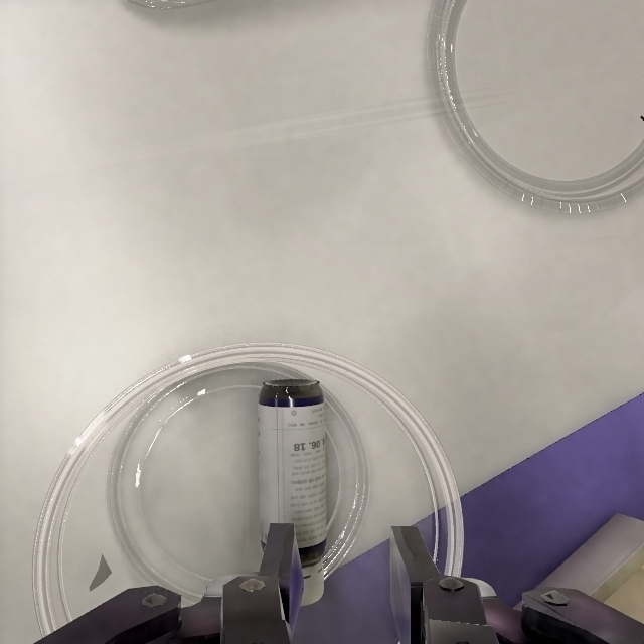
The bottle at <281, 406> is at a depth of 0.226 m.
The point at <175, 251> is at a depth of 0.241 m.
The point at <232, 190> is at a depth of 0.244 m.
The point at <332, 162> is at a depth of 0.252 m.
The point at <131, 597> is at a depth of 0.127 m.
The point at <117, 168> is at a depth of 0.235 m.
